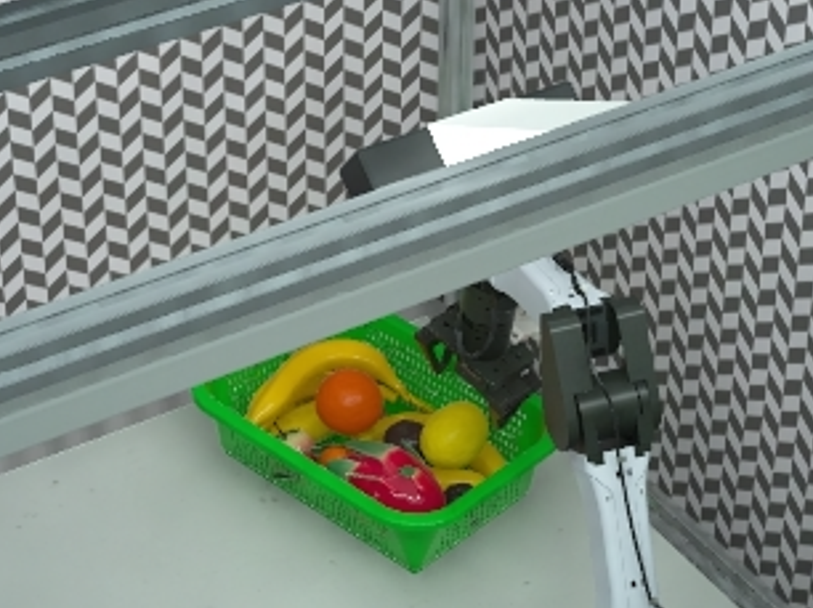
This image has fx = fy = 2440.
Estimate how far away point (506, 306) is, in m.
2.395
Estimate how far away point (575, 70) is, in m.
2.579
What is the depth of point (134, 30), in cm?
117.4
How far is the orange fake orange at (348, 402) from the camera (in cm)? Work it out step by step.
True size ≈ 7.4 cm
Endpoints: (314, 402), (382, 402)
Size in the image = 382 − 314 = 68 px
Depth = focal length × true size / size in the image = 2440 × 7.4 / 68 = 265.5 cm
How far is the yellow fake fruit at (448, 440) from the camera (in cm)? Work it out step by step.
True size ≈ 8.1 cm
Endpoints: (428, 461), (480, 409)
Size in the image = √((480 − 428)² + (461 − 409)²) = 74 px
Depth = focal length × true size / size in the image = 2440 × 8.1 / 74 = 267.1 cm
